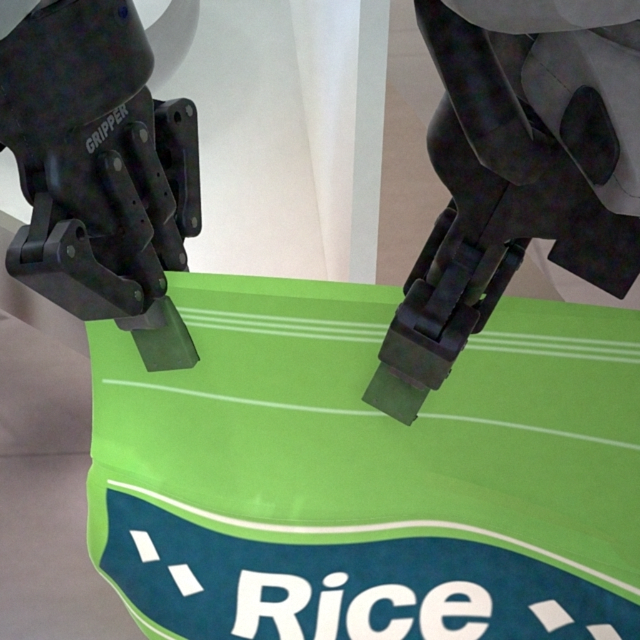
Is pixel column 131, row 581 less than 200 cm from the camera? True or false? True.
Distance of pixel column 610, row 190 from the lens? 65.9 cm.
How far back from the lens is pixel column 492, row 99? 66.4 cm.
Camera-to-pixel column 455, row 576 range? 86.4 cm.
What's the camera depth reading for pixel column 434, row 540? 86.3 cm.
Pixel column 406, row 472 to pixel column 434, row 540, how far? 3.2 cm.
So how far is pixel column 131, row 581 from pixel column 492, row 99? 35.6 cm.
